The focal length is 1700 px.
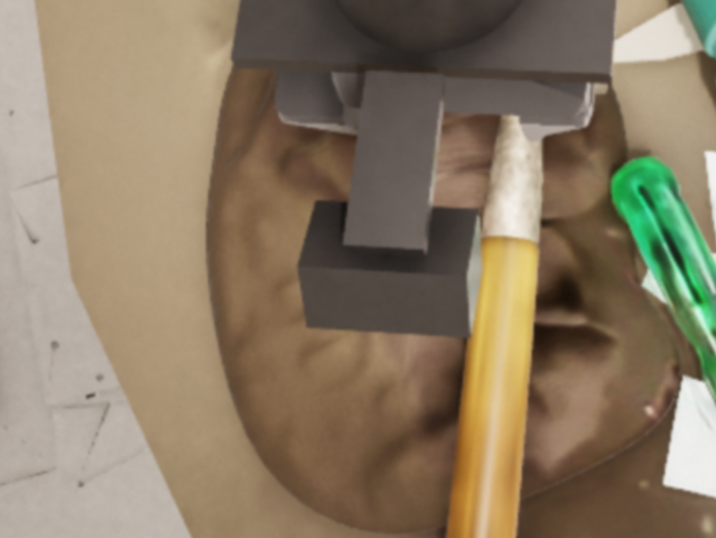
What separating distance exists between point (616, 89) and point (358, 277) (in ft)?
0.903

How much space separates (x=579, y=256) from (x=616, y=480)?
0.273 feet

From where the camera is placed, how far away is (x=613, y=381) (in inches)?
24.24

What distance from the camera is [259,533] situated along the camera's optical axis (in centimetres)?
66.6

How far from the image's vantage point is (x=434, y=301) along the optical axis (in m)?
0.418

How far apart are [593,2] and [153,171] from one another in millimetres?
300

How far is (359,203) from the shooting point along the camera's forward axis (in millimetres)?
419

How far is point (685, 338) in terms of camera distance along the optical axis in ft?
2.069

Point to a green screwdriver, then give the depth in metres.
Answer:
(677, 248), 0.613 metres

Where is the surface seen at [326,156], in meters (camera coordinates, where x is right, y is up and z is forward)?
(-0.012, 0.042, 0.636)

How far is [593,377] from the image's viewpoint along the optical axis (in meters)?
0.618

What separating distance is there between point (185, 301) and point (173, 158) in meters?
0.059

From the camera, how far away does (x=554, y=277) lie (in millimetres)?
630

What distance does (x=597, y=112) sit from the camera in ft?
2.108

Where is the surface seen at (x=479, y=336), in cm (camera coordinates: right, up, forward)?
(4.4, -2.4, 61.1)
